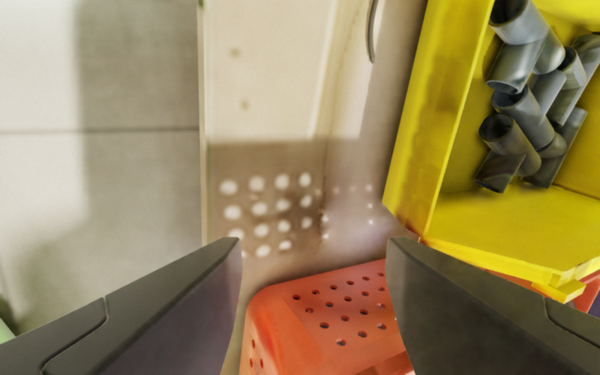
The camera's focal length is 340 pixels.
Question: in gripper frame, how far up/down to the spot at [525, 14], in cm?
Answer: It's 7.6 cm up.

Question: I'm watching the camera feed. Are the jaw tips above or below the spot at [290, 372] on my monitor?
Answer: In the photo, the jaw tips are above the spot at [290, 372].

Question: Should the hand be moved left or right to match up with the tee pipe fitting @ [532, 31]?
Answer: Right, that's it.

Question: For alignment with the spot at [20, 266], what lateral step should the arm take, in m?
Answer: Around 0.149 m to the left.

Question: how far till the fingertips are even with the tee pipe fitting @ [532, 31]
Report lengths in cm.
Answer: 13.3 cm or so.

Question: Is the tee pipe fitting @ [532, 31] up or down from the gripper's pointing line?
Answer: Shift up.

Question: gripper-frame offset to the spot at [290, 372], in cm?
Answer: Move 0.7 cm to the left, 6.9 cm down and 3.4 cm forward.

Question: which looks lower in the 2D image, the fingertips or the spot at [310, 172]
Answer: In the 2D image, the fingertips appear lower than the spot at [310, 172].

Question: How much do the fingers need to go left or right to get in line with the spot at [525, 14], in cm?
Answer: 11.6 cm to the right.

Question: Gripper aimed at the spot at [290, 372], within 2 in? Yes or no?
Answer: No.

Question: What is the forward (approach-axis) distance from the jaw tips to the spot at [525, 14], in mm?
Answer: 125 mm ahead.

